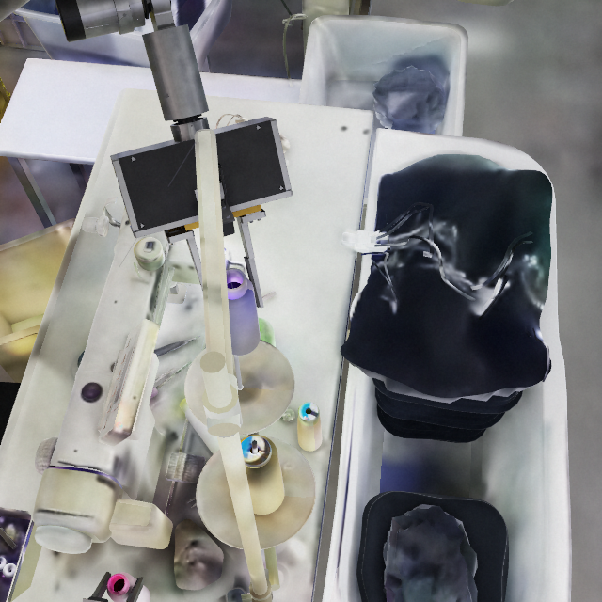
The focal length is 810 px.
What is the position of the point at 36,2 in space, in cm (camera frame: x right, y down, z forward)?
(-70.9, -79.9, 217.8)

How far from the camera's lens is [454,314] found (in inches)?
52.08

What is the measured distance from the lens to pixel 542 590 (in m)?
1.180

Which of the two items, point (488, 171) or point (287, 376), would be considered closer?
point (287, 376)

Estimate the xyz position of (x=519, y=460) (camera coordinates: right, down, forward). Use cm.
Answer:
(36.7, 26.8, 136.5)

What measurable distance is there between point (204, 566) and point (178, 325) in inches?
15.92

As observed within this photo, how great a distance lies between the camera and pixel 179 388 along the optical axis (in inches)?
51.77

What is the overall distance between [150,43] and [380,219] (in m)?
0.775

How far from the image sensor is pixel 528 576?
1.244 metres

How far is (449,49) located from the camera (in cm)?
204.0

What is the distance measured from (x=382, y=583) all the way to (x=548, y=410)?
0.380 m

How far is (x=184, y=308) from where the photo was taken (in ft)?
4.552

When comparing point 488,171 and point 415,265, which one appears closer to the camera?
point 415,265

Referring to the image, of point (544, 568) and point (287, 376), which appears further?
point (544, 568)

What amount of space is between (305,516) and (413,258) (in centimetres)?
61.4

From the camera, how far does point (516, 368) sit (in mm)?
1280

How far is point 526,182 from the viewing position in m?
1.438
